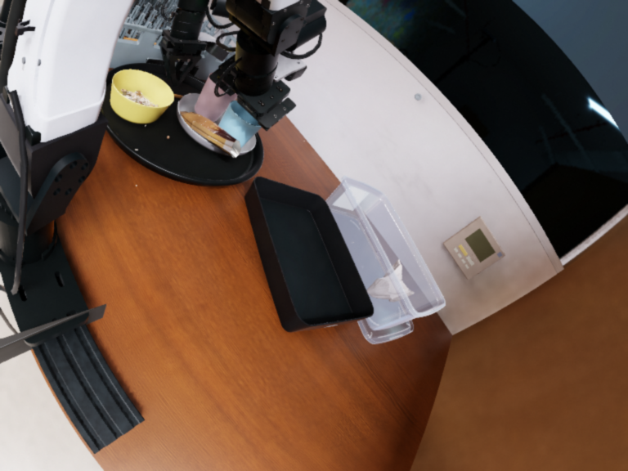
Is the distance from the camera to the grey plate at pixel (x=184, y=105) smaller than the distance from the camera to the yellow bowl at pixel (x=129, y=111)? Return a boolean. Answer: False
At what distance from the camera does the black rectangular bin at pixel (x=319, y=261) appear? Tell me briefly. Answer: Roughly 21.7 in from the viewpoint.
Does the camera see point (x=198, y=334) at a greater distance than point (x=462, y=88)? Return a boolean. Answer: False
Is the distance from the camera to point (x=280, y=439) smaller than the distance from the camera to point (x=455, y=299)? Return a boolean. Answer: True
